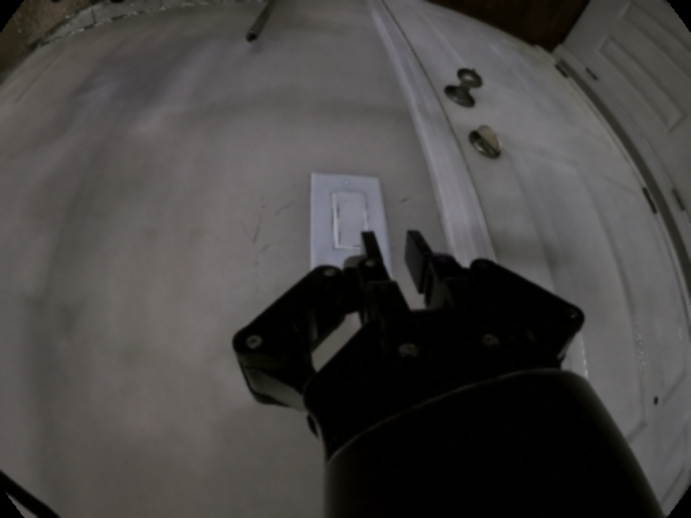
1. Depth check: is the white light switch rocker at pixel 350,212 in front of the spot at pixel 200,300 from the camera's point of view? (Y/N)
N
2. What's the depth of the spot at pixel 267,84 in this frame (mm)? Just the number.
367
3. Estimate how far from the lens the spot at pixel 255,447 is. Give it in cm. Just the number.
19
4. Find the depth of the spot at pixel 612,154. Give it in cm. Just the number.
61
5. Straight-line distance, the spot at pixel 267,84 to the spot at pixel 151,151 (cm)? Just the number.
20
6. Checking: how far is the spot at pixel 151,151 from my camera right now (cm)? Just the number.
29
